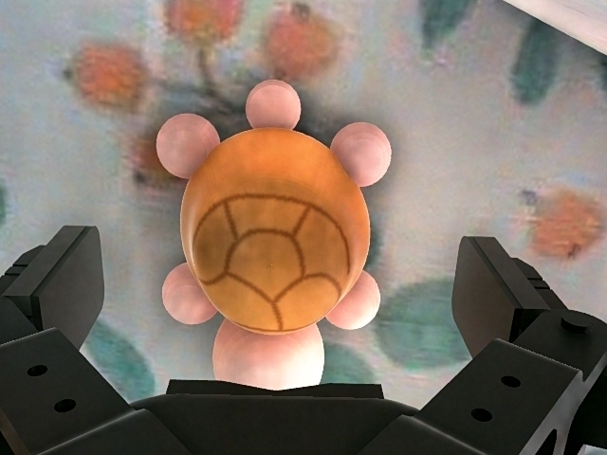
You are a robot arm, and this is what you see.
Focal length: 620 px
Q1. depth from camera for the small orange toy turtle at (267,235)
Report lengths in cm.
A1. The small orange toy turtle at (267,235) sits about 13.7 cm away.

Q2. Point (375,137) is how far from the small orange toy turtle at (267,235)? Report lengths in cm.
A2. I'd say 3.6 cm.

Q3. State how much farther from the camera point (203,142) is than point (125,415). Report lengths in cm.
A3. Just about 7.6 cm.

